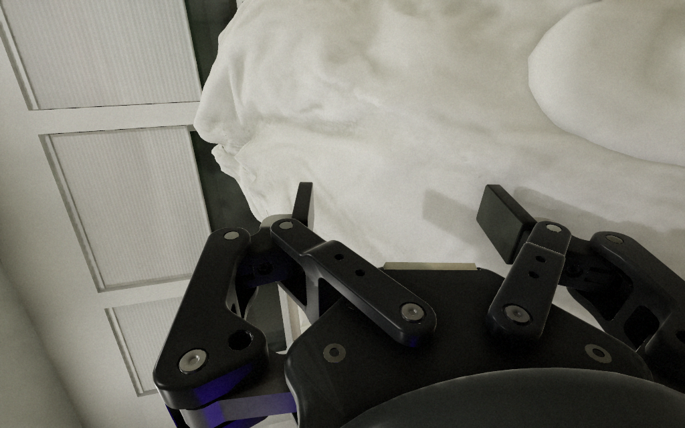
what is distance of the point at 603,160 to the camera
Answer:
Approx. 14.9 cm
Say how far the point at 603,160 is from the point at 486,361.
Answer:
Approx. 13.5 cm
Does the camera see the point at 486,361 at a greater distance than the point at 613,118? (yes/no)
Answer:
No
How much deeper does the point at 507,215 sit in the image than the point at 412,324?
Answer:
Approx. 6.2 cm
